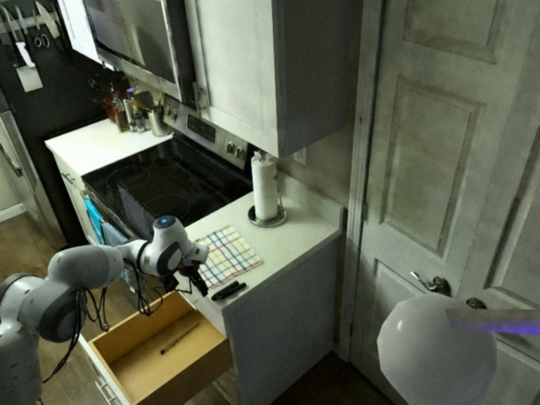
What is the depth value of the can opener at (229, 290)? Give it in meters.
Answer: 1.65 m
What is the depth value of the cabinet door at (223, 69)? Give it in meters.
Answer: 1.54 m
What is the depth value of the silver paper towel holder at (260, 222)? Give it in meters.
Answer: 1.97 m
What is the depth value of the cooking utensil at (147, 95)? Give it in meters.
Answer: 2.59 m
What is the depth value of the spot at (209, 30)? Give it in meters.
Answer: 1.51 m
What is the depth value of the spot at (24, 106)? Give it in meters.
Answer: 2.63 m
